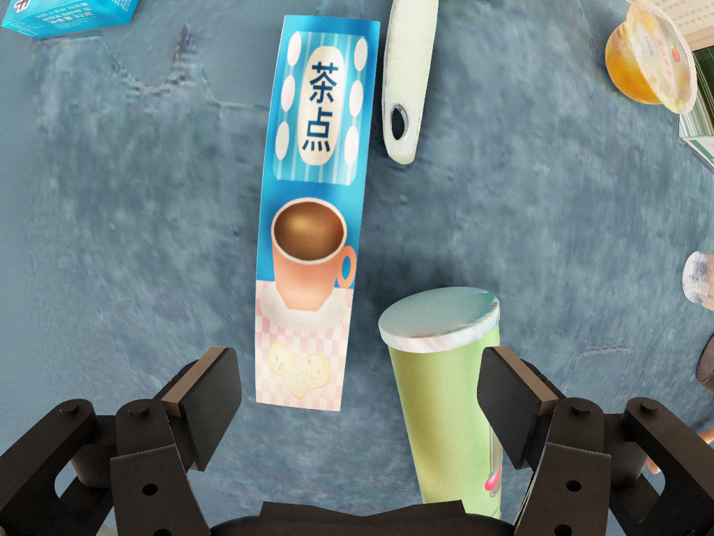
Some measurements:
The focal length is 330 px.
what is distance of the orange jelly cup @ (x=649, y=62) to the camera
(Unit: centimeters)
13.5 centimeters
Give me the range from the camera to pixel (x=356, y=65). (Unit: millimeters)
148 millimeters
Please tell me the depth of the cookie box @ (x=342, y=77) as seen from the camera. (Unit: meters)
0.149 meters
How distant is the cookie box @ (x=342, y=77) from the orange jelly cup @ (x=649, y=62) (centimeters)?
21.5 centimeters
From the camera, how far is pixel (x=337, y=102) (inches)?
6.0 inches
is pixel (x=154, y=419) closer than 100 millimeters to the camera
yes
